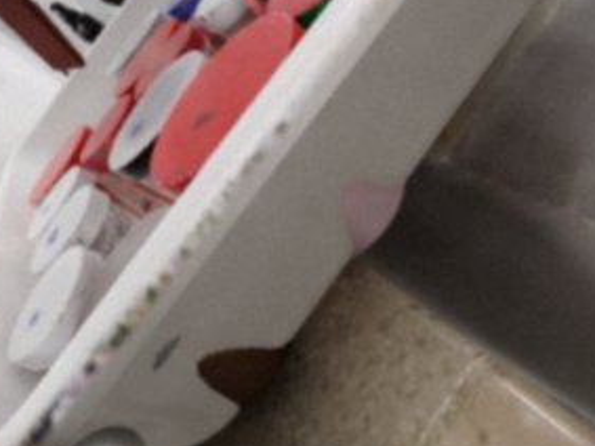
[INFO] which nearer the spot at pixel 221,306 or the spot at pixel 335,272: The spot at pixel 221,306.
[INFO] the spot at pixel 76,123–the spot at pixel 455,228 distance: 329 millimeters.
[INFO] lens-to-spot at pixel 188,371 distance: 120 millimeters.
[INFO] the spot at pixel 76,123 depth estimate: 406 millimeters.
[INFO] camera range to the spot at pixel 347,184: 124 millimeters.
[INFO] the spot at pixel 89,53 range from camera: 396 millimeters.
